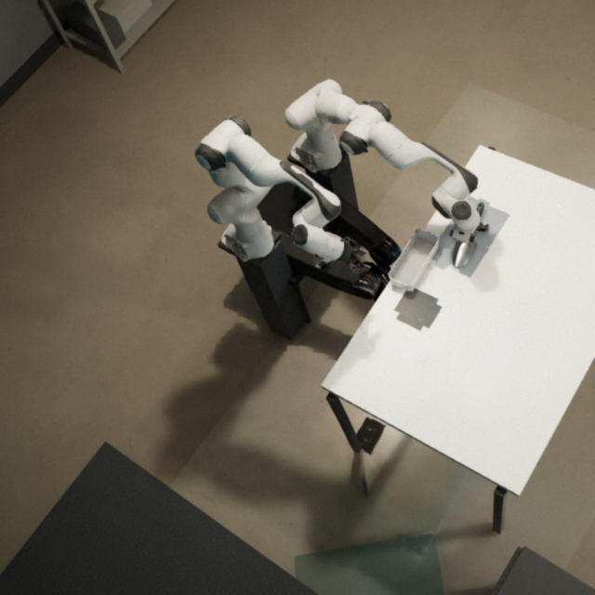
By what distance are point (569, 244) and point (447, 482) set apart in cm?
114.1

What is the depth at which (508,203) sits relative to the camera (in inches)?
130.55

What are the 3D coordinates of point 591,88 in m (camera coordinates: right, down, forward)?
(1.550, -1.099, 4.438)

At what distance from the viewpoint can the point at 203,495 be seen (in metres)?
3.753

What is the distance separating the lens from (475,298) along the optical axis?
314.6cm

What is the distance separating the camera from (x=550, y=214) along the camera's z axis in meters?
3.260

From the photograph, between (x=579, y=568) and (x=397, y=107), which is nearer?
(x=579, y=568)

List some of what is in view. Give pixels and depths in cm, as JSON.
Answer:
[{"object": "grey plastic basket", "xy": [422, 256], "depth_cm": 326.5}]

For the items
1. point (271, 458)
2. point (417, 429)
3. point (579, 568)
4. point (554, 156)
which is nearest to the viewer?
point (417, 429)

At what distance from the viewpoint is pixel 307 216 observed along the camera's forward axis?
2810 millimetres

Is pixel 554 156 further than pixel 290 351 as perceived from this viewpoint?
Yes

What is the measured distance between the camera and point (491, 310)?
3112 mm

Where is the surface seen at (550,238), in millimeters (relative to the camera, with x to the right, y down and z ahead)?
(965, -225, 3211)

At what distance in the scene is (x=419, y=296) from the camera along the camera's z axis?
3.190 metres

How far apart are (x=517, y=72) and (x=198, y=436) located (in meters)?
2.576

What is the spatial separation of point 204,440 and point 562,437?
1586 mm

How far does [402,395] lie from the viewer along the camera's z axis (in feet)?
9.895

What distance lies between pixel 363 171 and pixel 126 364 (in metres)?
1.573
